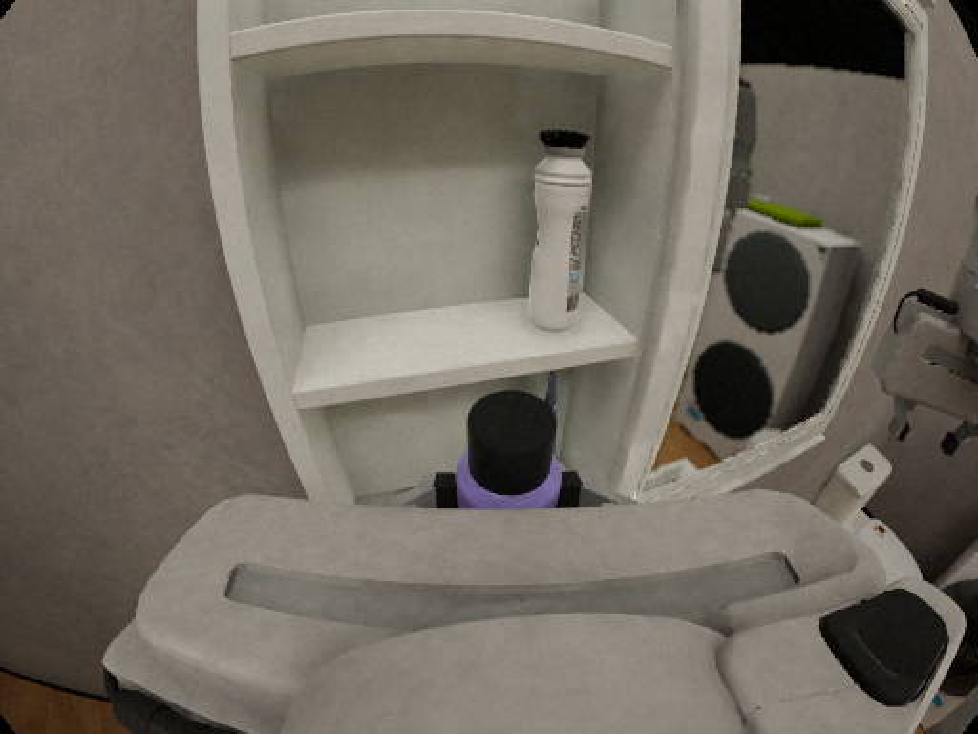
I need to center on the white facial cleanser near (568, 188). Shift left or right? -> right
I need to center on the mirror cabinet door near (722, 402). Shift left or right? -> right
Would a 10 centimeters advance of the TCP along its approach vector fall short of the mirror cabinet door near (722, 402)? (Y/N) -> Y
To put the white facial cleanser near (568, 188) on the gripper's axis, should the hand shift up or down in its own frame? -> up
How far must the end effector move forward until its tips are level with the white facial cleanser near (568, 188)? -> 4.1 inches
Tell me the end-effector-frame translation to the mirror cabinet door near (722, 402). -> right by 9.1 inches / down by 0.8 inches / forward by 7.8 inches
